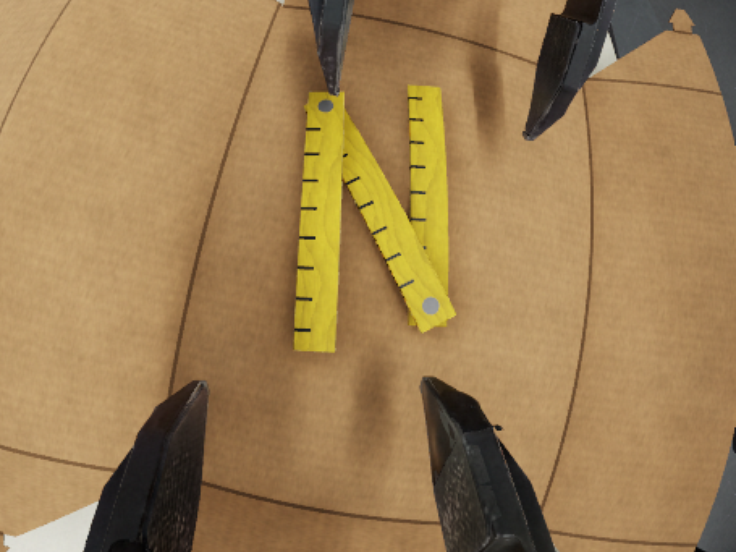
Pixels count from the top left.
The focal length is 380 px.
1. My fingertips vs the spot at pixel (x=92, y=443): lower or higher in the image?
Higher
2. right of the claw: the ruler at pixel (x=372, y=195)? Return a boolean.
True
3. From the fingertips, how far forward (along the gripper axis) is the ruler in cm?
7.7 cm
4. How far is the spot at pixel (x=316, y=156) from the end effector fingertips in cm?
9.5 cm
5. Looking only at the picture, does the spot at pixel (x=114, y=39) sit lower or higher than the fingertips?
Higher
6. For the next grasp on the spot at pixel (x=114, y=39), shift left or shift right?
Left
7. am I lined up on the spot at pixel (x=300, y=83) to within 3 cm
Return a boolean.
False
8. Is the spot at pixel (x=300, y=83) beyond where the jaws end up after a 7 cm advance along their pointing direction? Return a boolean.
True
